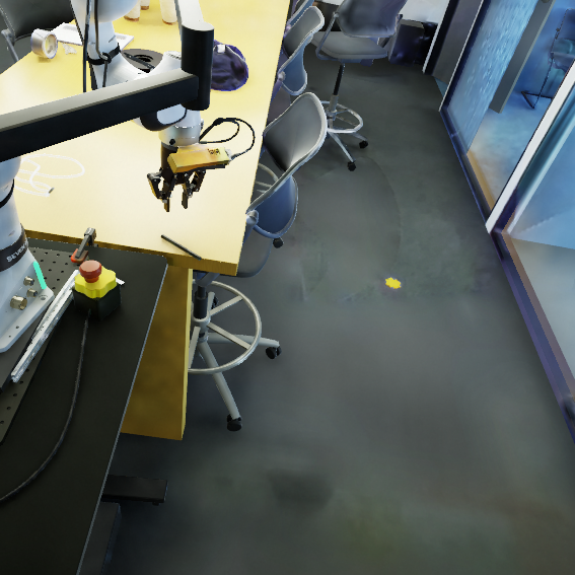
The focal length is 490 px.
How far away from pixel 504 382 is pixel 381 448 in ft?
2.563

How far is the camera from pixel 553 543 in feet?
6.023

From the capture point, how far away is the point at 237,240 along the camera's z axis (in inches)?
48.35

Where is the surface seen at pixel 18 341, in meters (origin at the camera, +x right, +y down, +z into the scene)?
(-0.472, 0.094, 0.859)

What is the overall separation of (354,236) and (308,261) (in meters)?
0.414

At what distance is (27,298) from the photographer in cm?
90.0

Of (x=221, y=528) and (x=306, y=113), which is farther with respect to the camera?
(x=221, y=528)

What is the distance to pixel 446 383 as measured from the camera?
230.2 centimetres

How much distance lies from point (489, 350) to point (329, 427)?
101.6 cm

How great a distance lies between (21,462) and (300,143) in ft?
3.518

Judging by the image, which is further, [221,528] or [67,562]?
[221,528]

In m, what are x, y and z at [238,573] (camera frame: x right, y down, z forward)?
(-0.156, 0.918, 1.582)

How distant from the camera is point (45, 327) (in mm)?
898

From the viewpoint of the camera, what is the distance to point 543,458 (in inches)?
82.45

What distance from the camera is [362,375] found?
7.384ft

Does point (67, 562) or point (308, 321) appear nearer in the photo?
point (67, 562)

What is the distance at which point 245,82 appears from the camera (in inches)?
76.60

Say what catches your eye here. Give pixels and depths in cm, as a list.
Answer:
- stop button (106,294): 94.1 cm
